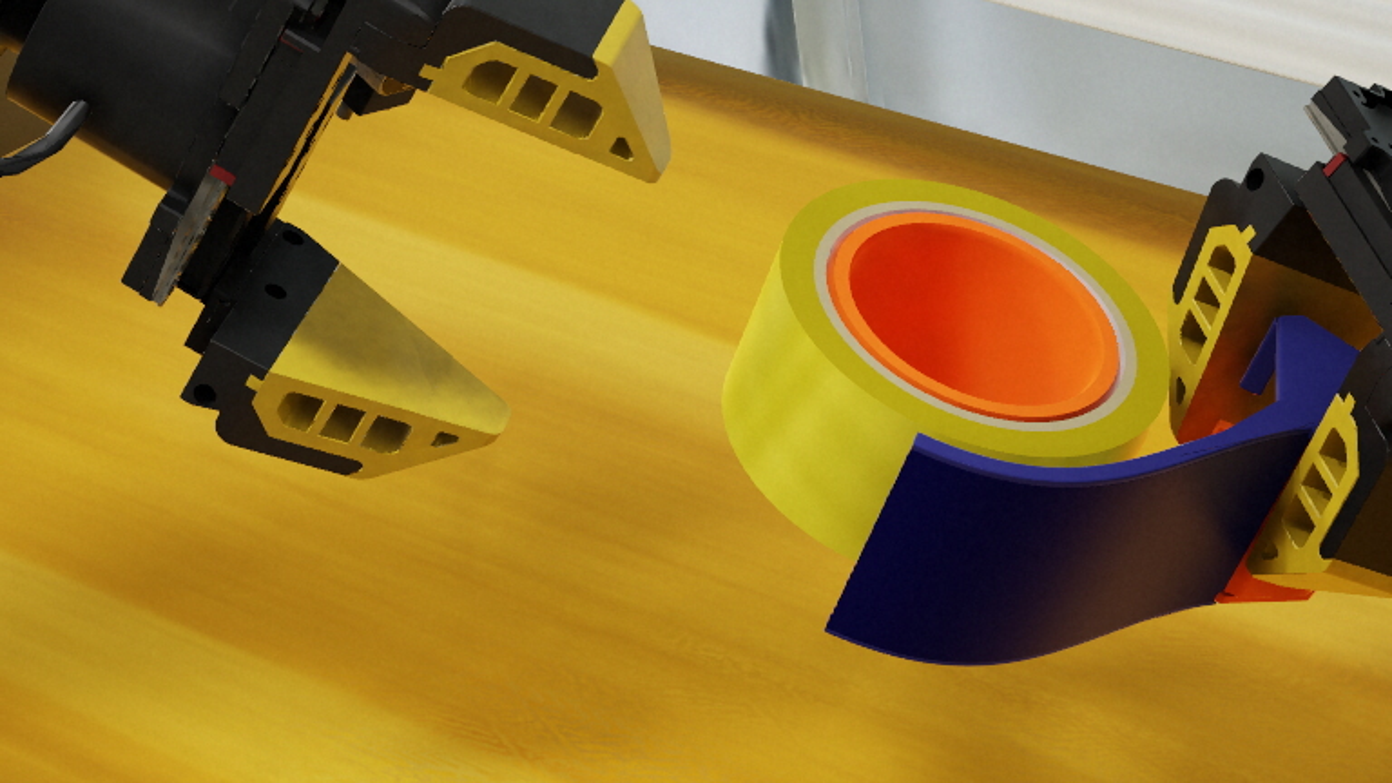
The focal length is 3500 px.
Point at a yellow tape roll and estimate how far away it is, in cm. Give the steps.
Location: (831, 477)
Endpoints: (723, 420), (1119, 273)
Apparent size = √((1119 − 723)² + (420 − 273)²) = 422 px
Real size ≈ 10.6 cm
Distance from the camera = focal length × real size / apparent size = 3500 × 10.6 / 422 = 87.9 cm
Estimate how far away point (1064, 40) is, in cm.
192.2
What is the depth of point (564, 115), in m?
0.820
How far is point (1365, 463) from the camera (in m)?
0.800
